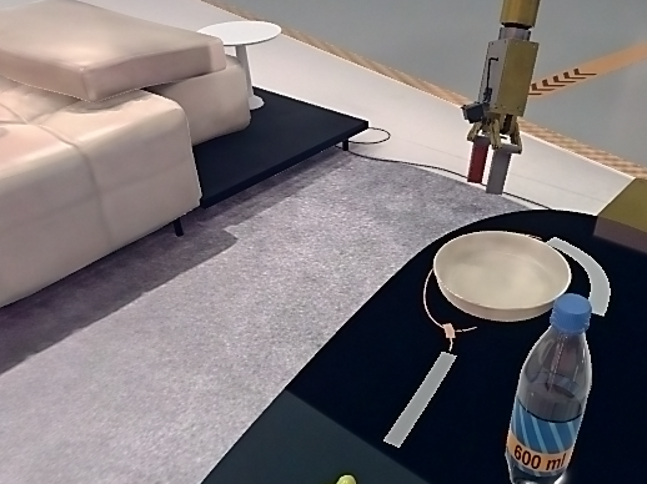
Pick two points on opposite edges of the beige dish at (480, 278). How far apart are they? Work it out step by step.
True size ≈ 19.2 cm
Edges: (436, 276), (570, 276)
Size in pixels = 570 - 436 = 134 px
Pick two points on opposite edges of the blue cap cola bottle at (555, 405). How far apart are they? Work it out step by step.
True size ≈ 6.2 cm
Edges: (515, 395), (584, 413)
Size in pixels = √((584 - 515)² + (413 - 395)²) = 71 px
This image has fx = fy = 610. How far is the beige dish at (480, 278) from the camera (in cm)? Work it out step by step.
Depth = focal length · true size / size in pixels = 610 · 19.2 / 134 = 87.4 cm
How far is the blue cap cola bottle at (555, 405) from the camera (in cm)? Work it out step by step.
Depth = focal length · true size / size in pixels = 610 · 6.2 / 71 = 53.3 cm
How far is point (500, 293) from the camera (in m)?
0.884
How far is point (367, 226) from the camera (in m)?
1.762
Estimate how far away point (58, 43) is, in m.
1.611
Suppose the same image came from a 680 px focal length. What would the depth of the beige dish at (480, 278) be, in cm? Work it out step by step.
Depth = focal length · true size / size in pixels = 680 · 19.2 / 134 = 97.4 cm
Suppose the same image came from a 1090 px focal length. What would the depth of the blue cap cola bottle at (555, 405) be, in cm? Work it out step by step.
Depth = focal length · true size / size in pixels = 1090 · 6.2 / 71 = 95.2 cm
